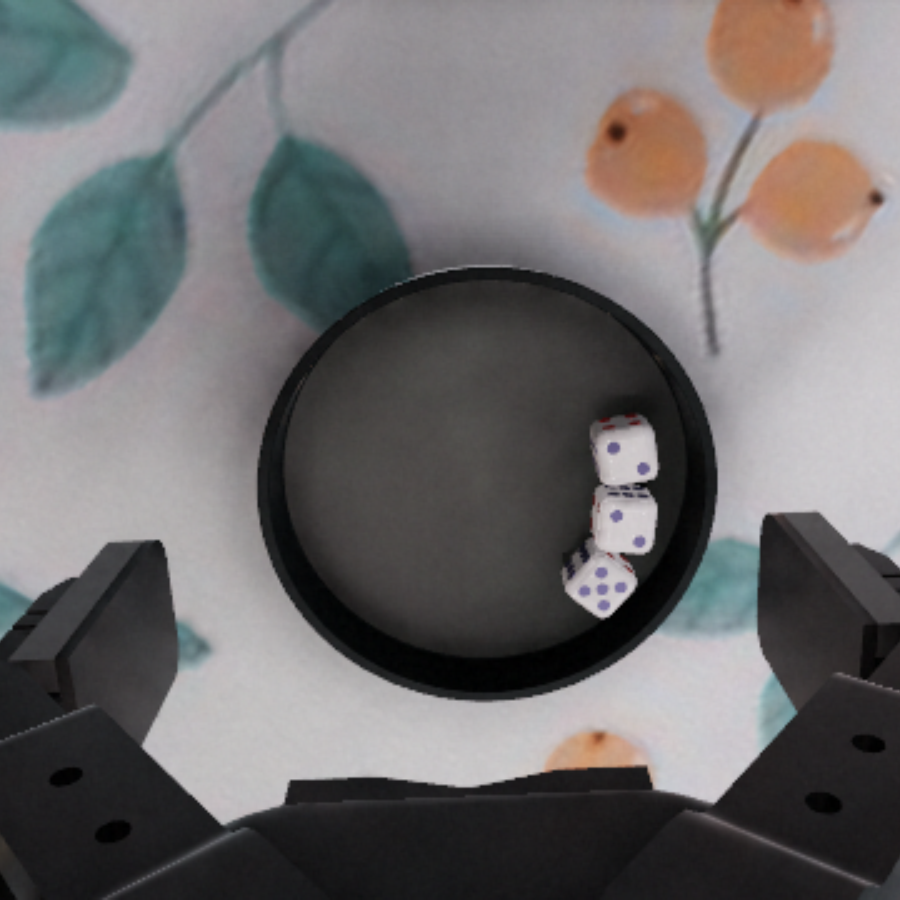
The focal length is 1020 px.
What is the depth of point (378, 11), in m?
0.175
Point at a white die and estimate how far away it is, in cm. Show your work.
Position in the image: (593, 573)
Edges: (572, 556), (624, 599)
Size in pixels = √((624 − 572)² + (599 − 556)²) = 67 px
Actual size ≈ 1.3 cm
Distance = focal length × actual size / size in pixels = 1020 × 1.3 / 67 = 19.8 cm
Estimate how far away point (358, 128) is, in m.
0.181
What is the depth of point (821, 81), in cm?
17.9
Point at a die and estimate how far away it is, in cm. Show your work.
Position in the image: (611, 456)
Edges: (619, 415), (628, 482)
Size in pixels = √((628 − 619)² + (482 − 415)²) = 68 px
Actual size ≈ 1.3 cm
Distance = focal length × actual size / size in pixels = 1020 × 1.3 / 68 = 19.5 cm
